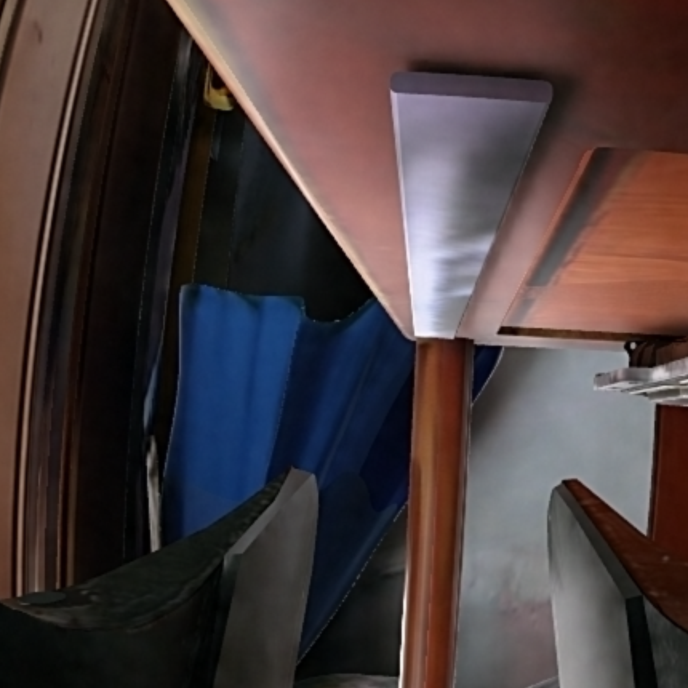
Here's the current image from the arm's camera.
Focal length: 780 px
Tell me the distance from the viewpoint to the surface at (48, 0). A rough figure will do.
Around 0.60 meters.
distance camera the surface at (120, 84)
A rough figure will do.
Its depth is about 0.69 meters.
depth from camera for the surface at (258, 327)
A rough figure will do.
It's 0.62 meters away.
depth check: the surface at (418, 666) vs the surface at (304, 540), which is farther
That would be the surface at (418, 666).
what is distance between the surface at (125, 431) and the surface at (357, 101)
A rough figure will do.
That's roughly 0.66 meters.
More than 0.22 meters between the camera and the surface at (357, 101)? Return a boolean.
False
